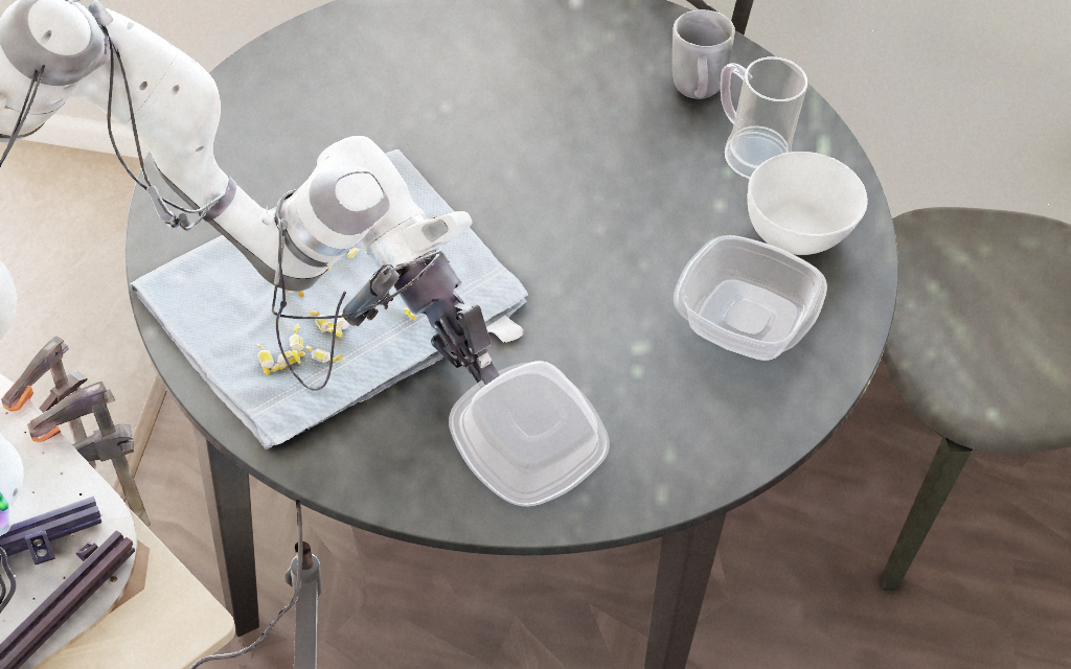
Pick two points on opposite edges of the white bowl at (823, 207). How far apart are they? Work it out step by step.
True span: about 16.4 cm
Endpoints: (748, 203), (867, 203)
Apparent span = 867 - 748 = 119 px
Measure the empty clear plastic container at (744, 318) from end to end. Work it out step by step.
True span: about 18.3 cm
Endpoints: (686, 265), (810, 327)
Apparent span = sqrt((810 - 686)^2 + (327 - 265)^2) = 139 px
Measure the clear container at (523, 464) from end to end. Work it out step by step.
True span: about 16.4 cm
Endpoints: (474, 473), (582, 392)
Apparent span = sqrt((582 - 474)^2 + (473 - 392)^2) = 135 px
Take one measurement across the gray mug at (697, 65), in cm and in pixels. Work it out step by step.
True span: about 12.9 cm
Endpoints: (692, 98), (707, 10)
Apparent span = sqrt((707 - 692)^2 + (98 - 10)^2) = 89 px
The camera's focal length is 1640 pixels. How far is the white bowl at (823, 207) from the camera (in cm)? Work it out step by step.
Distance = focal length * true span / apparent span = 1640 * 16.4 / 119 = 226.0 cm
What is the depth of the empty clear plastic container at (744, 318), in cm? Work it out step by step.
Distance = focal length * true span / apparent span = 1640 * 18.3 / 139 = 215.9 cm
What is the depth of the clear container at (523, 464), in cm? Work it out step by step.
Distance = focal length * true span / apparent span = 1640 * 16.4 / 135 = 199.2 cm
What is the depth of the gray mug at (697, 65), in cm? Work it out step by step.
Distance = focal length * true span / apparent span = 1640 * 12.9 / 89 = 237.7 cm
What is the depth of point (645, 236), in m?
2.27
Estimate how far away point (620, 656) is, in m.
2.69
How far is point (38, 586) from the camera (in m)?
1.85
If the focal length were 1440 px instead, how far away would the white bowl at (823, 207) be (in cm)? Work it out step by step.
Distance = focal length * true span / apparent span = 1440 * 16.4 / 119 = 198.5 cm
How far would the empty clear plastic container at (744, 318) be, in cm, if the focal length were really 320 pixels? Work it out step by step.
Distance = focal length * true span / apparent span = 320 * 18.3 / 139 = 42.1 cm
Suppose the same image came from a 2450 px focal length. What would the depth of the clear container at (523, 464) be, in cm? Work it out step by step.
Distance = focal length * true span / apparent span = 2450 * 16.4 / 135 = 297.6 cm
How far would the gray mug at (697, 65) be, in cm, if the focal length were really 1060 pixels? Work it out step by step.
Distance = focal length * true span / apparent span = 1060 * 12.9 / 89 = 153.6 cm
